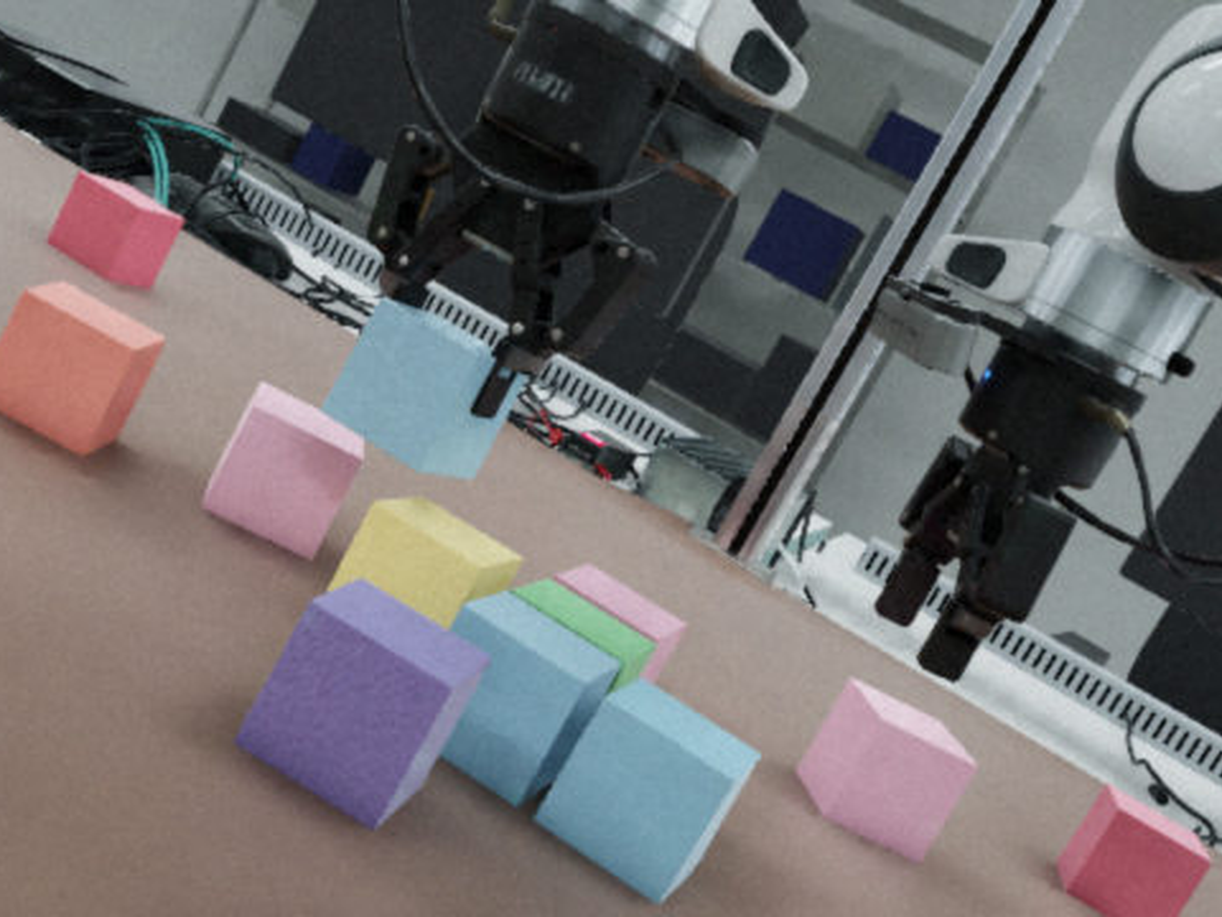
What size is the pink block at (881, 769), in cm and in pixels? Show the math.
Real size ≈ 8.1 cm
Edges: (819, 733), (951, 810)
Size in pixels = √((951 - 819)² + (810 - 733)²) = 153 px
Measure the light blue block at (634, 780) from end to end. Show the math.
Real size ≈ 7.0 cm
Edges: (576, 743), (715, 833)
Size in pixels = √((715 - 576)² + (833 - 743)²) = 166 px
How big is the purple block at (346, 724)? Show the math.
Real size ≈ 7.9 cm
Edges: (308, 789), (414, 611)
Size in pixels = √((414 - 308)² + (789 - 611)²) = 207 px
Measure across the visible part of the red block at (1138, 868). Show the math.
Real size ≈ 7.7 cm
Edges: (1075, 830), (1190, 899)
Size in pixels = √((1190 - 1075)² + (899 - 830)²) = 134 px
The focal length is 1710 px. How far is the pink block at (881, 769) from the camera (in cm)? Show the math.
Depth = focal length × real size / size in pixels = 1710 × 8.1 / 153 = 90.5 cm
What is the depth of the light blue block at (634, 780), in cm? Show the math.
Depth = focal length × real size / size in pixels = 1710 × 7.0 / 166 = 72.1 cm
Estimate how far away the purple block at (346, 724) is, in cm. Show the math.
Depth = focal length × real size / size in pixels = 1710 × 7.9 / 207 = 65.3 cm
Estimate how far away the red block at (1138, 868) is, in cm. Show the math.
Depth = focal length × real size / size in pixels = 1710 × 7.7 / 134 = 98.3 cm
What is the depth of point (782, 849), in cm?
81.6
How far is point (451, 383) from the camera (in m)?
0.774
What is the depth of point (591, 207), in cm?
77.0
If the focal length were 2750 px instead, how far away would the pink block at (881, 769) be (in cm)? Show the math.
Depth = focal length × real size / size in pixels = 2750 × 8.1 / 153 = 145.6 cm
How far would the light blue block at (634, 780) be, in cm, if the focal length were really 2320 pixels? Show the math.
Depth = focal length × real size / size in pixels = 2320 × 7.0 / 166 = 97.8 cm
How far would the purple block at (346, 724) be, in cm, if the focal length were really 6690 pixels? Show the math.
Depth = focal length × real size / size in pixels = 6690 × 7.9 / 207 = 255.3 cm
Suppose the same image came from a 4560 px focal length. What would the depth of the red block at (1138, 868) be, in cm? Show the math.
Depth = focal length × real size / size in pixels = 4560 × 7.7 / 134 = 262.0 cm
